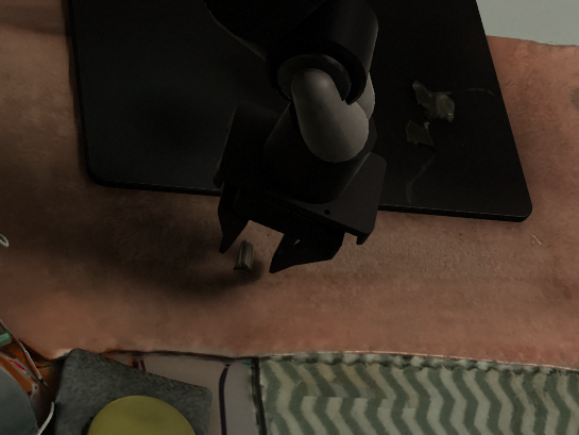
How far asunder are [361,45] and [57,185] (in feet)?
0.859

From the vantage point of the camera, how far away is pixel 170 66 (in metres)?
1.243

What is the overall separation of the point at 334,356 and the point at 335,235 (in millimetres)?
103

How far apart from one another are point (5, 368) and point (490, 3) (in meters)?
1.634

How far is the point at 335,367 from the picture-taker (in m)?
1.155

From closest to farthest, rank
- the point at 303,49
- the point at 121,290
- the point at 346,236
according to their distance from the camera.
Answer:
the point at 303,49, the point at 121,290, the point at 346,236

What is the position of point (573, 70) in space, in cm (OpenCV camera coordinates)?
(22.4, -11.6, 140.3)

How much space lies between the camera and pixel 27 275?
1.110 meters

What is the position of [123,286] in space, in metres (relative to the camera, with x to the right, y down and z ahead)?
(-0.105, 0.044, 1.131)

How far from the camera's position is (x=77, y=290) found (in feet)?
3.664

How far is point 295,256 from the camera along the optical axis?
3.676 feet

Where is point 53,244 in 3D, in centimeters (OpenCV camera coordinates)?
(-14.9, 1.7, 113.1)

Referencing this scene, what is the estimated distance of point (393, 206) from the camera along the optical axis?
4.080 feet

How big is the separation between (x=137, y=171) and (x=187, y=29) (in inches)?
5.51

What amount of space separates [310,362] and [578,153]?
1.053ft

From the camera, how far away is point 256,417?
1119mm

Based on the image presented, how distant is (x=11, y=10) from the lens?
48.39 inches

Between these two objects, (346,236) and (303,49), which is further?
(346,236)

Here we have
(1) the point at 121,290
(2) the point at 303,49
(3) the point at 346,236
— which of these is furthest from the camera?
(3) the point at 346,236

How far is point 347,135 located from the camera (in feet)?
3.360

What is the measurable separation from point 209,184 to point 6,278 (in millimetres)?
162

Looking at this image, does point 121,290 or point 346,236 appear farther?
point 346,236
